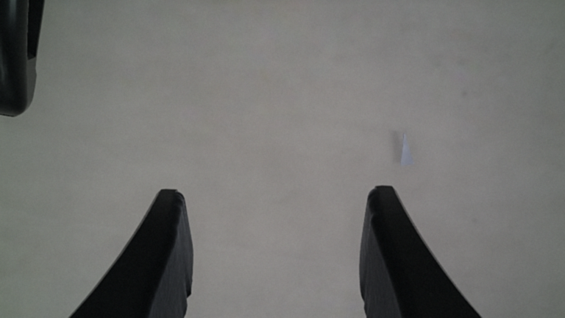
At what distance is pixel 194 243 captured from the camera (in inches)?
9.62

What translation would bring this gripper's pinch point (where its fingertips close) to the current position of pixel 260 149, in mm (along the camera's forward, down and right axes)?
(89, -18, -7)

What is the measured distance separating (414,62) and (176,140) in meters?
0.093

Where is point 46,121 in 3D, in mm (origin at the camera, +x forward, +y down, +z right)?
(222, -13, -85)

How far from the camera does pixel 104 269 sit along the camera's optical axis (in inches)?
9.63

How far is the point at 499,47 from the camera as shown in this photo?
0.751 feet

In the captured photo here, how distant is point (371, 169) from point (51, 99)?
0.400 ft

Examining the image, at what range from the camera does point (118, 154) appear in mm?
229

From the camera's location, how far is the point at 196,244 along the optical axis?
0.245m

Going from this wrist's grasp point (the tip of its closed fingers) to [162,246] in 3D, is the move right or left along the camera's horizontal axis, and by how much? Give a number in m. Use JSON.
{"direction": "left", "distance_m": 0.022}

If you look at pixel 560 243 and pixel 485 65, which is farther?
pixel 560 243

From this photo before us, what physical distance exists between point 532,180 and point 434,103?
0.182ft

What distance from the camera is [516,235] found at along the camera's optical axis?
10.15 inches

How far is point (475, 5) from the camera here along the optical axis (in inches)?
8.76

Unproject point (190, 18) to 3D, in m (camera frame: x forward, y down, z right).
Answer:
(0.214, -0.049, -0.032)

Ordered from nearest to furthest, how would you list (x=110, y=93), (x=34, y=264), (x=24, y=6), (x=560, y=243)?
(x=24, y=6), (x=110, y=93), (x=34, y=264), (x=560, y=243)

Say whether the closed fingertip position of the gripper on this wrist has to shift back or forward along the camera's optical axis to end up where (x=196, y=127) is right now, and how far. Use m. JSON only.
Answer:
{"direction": "forward", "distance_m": 0.083}

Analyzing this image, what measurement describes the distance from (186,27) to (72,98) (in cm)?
4.8

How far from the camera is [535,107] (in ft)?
0.783

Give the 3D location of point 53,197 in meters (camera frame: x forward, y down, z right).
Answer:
(0.232, 0.015, -0.086)

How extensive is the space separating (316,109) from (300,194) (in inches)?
1.38

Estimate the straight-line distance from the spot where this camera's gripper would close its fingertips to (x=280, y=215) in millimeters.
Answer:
99

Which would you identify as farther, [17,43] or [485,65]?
[485,65]

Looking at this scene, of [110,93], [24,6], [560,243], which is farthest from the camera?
[560,243]

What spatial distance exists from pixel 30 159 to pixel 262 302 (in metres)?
0.108

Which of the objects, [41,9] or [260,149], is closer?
[41,9]

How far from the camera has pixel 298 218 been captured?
0.245m
